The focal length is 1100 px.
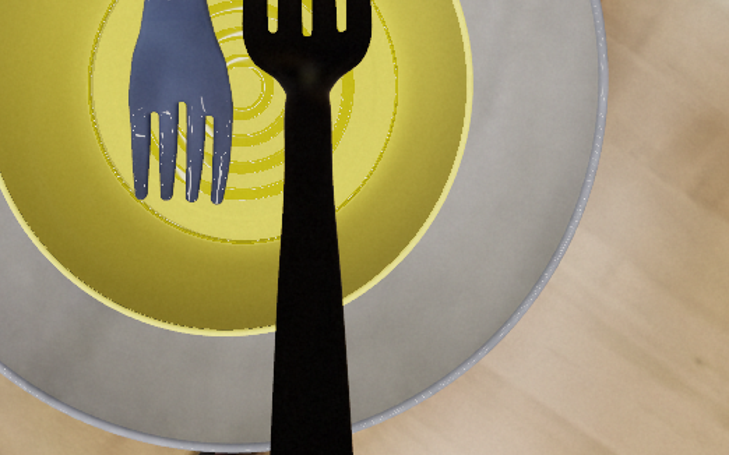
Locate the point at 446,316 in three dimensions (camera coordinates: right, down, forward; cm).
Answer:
(2.0, 2.2, 28.2)

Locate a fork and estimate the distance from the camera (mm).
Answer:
(165, 76), 285 mm

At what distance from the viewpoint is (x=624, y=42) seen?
1.097 feet

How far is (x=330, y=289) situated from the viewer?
17.5cm

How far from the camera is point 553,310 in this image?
34.9 cm

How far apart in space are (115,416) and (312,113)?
11.7 cm

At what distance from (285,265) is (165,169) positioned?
130mm

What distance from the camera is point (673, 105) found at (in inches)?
13.35

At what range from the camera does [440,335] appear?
27.9cm

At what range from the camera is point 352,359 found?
286 millimetres

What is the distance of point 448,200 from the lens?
297 mm

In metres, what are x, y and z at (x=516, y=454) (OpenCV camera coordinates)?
(0.047, 0.071, 0.356)

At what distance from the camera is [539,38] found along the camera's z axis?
273mm
